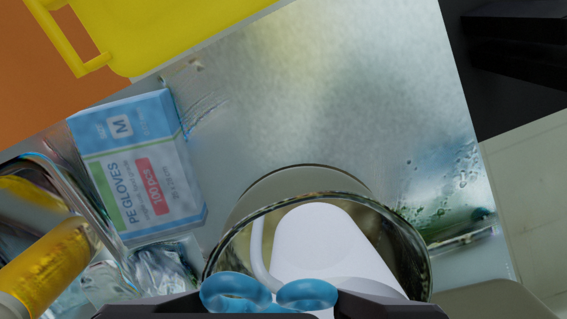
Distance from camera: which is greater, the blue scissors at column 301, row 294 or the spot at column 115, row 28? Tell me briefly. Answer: Probably the spot at column 115, row 28.
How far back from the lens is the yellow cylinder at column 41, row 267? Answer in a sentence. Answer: It's about 367 mm away.
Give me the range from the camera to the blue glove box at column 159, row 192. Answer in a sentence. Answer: The blue glove box at column 159, row 192 sits about 420 mm away.
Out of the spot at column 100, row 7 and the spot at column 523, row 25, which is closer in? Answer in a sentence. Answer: The spot at column 100, row 7 is in front.
